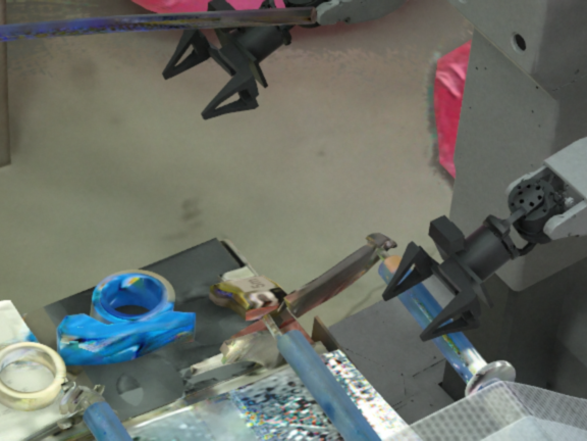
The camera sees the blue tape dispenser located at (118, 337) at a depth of 3.46 m.
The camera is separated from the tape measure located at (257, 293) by 3.55 m.
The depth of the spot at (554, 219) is 3.39 m.
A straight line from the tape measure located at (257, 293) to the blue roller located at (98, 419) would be 0.34 m long.
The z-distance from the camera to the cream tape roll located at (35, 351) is 3.46 m.
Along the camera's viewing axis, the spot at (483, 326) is 4.03 m out.
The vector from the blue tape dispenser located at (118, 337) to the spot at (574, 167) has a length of 0.62 m.
